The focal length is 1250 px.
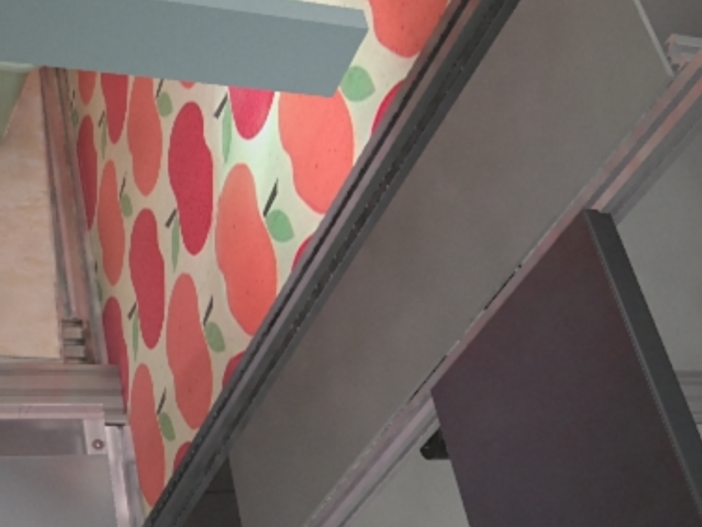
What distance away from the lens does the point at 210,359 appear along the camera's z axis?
1.380m

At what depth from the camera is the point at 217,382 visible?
1.359 metres

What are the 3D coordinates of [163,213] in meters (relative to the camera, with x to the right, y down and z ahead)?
(-0.231, -0.061, 1.541)

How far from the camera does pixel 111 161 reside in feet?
5.842

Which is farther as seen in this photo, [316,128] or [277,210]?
[277,210]

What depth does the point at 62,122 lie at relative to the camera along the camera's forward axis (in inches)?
79.27

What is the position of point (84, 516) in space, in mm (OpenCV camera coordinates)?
(-336, 319, 1561)

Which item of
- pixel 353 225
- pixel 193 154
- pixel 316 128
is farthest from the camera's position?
pixel 193 154

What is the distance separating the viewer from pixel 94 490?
5.208 feet

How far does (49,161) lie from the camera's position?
191.5 centimetres

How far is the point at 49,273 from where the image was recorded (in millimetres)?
1763

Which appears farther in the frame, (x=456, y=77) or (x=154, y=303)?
(x=154, y=303)

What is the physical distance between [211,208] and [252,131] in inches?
5.46

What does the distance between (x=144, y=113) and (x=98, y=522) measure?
527mm

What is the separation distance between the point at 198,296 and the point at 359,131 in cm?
42.6

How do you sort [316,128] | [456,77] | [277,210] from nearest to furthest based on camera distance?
1. [456,77]
2. [316,128]
3. [277,210]

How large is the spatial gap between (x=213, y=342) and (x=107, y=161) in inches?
20.81

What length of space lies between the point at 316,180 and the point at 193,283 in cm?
34.6

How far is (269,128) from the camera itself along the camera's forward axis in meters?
1.239

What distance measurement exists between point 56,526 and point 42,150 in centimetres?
61.4

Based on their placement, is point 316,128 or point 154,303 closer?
point 316,128

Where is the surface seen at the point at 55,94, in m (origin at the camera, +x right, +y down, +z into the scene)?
(-0.477, -0.272, 2.031)

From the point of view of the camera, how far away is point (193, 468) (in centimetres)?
133.9
